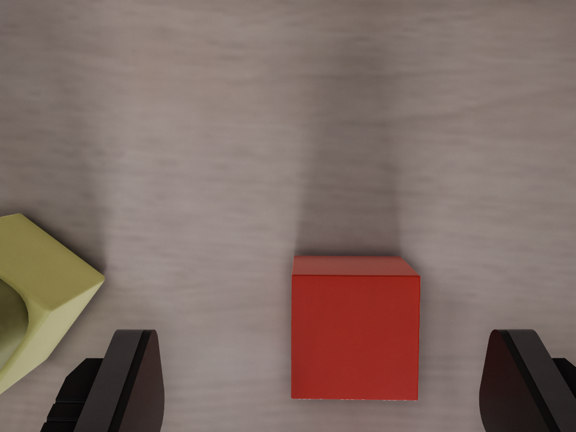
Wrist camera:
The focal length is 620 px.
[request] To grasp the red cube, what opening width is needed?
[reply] 3.0 centimeters.
